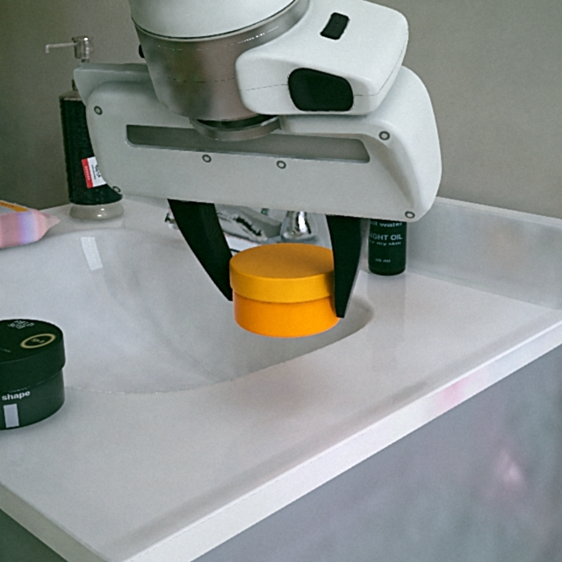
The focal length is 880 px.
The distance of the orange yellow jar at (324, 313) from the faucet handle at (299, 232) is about 0.28 m.
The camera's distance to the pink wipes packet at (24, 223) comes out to 0.91 m.
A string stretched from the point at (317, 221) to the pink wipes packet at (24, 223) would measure 0.30 m.
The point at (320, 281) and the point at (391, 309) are 0.19 m apart.
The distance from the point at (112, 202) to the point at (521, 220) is 0.48 m.
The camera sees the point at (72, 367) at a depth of 0.88 m.
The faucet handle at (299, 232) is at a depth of 0.83 m.
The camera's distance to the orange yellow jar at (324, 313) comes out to 0.55 m.
